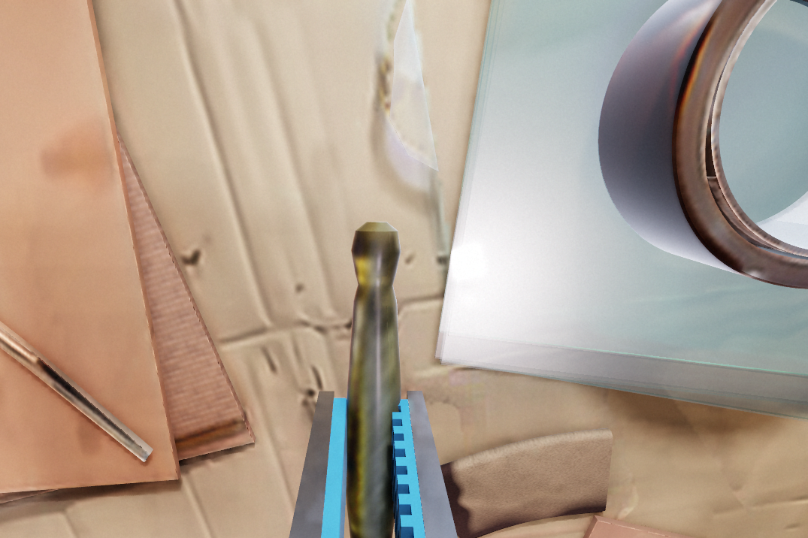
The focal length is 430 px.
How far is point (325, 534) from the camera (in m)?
0.071
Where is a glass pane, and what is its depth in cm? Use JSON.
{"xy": [546, 357], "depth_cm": 17.8}
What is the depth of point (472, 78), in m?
0.163
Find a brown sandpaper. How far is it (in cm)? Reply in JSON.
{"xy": [512, 491], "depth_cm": 20.0}
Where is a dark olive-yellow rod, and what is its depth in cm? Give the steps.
Position in the image: (373, 519)
Endpoints: (347, 381), (401, 381)
Size in pixels = 401 - 347 = 54 px
Real size ~ 1.2 cm
Distance from the camera = focal length * real size / size in pixels = 430 * 1.2 / 54 = 9.6 cm
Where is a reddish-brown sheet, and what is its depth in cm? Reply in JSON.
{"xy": [217, 418], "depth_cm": 19.5}
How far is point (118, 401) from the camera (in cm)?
18.9
